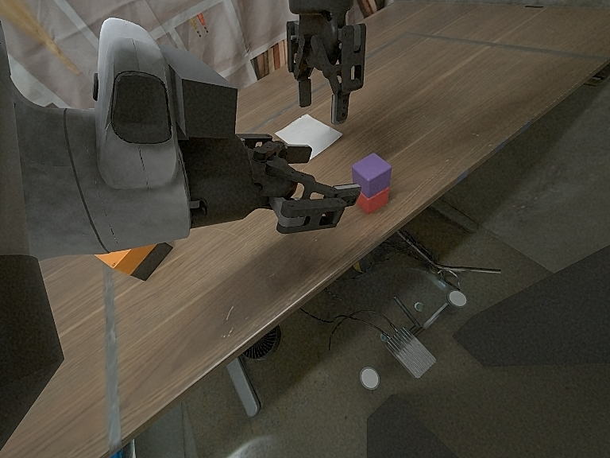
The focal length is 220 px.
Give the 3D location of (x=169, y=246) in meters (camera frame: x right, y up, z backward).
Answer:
(-0.264, -0.033, -0.424)

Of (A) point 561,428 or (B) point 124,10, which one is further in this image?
(A) point 561,428

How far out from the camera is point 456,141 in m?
0.407

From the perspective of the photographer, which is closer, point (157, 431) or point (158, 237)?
point (158, 237)

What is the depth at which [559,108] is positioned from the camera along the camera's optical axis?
0.677 meters

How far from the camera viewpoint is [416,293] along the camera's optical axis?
108.3 cm

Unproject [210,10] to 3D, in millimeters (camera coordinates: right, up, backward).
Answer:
(-264, 613, -610)

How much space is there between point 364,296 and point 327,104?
2.999ft

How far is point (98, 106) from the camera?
0.336 ft

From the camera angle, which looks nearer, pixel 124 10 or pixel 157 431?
pixel 124 10

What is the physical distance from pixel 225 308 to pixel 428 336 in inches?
39.42

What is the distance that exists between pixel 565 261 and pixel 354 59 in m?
1.287

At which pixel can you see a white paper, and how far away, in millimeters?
(314, 128), 535 millimeters

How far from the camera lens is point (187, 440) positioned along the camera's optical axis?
0.982 meters

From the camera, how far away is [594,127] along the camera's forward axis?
64.0 cm

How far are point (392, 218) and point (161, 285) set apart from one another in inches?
16.49

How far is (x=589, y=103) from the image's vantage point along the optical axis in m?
0.622

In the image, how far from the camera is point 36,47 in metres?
0.466
